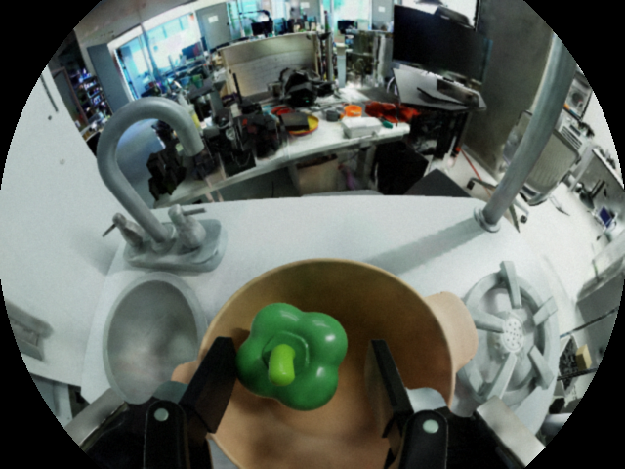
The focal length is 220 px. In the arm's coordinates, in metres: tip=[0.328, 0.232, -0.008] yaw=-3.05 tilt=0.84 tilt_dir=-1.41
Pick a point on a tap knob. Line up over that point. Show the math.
Tap knob: pixel (192, 229)
Where the gripper would land: (309, 356)
Gap right in the picture ≈ -0.111 m
Gap up in the picture ≈ 0.104 m
Picture right, in the arm's axes = (cos(yaw), sin(yaw)) = (cos(-3.05), sin(-3.05)) = (-0.996, -0.091)
Picture up, in the arm's axes = (-sin(yaw), cos(yaw)) = (0.091, -0.996)
Move = gap right × picture right + gap up × picture up = -0.111 × (-0.996, -0.091) + 0.104 × (0.091, -0.996) = (0.120, -0.093) m
New position = tip + move = (0.328, 0.232) + (0.120, -0.093) = (0.448, 0.139) m
Distance to move = √(0.120² + (-0.093)²) = 0.152 m
Already lined up (within 0.02 m)? 0.152 ≥ 0.02, so no
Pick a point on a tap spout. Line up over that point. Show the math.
Tap spout: pixel (151, 111)
Where the gripper would land: (309, 356)
Gap right in the picture ≈ -0.117 m
Gap up in the picture ≈ 0.142 m
Picture right, in the arm's axes = (cos(yaw), sin(yaw)) = (cos(-3.05), sin(-3.05)) = (-0.996, -0.091)
Picture up, in the arm's axes = (-sin(yaw), cos(yaw)) = (0.091, -0.996)
Move = gap right × picture right + gap up × picture up = -0.117 × (-0.996, -0.091) + 0.142 × (0.091, -0.996) = (0.129, -0.131) m
New position = tip + move = (0.328, 0.232) + (0.129, -0.131) = (0.457, 0.101) m
Distance to move = √(0.129² + (-0.131)²) = 0.184 m
Already lined up (within 0.02 m)? 0.184 ≥ 0.02, so no
